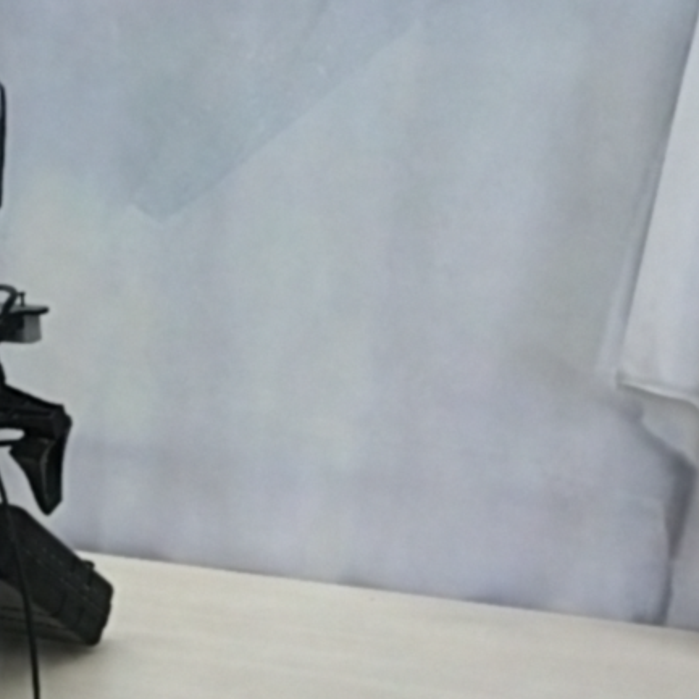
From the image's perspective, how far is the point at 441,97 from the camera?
1.653 metres

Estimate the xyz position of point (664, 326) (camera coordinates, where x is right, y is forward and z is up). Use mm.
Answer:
(281, 1596, 19)

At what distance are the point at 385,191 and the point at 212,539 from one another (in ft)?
1.277

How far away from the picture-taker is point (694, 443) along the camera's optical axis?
1.643 meters

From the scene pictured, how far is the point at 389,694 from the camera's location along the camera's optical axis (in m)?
1.426

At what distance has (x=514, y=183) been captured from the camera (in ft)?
5.408

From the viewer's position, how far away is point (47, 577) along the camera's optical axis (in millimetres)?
1370

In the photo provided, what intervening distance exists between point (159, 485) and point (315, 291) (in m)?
0.258

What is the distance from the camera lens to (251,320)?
1721 millimetres

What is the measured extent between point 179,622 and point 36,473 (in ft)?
1.164

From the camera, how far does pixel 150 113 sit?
171.4 centimetres

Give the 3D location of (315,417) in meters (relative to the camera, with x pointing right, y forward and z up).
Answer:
(-0.033, 1.723, -0.067)

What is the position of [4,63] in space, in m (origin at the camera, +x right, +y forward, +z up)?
(-0.340, 1.741, 0.281)

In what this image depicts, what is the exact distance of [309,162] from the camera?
5.539 feet

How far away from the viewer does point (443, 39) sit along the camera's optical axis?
1.646 m
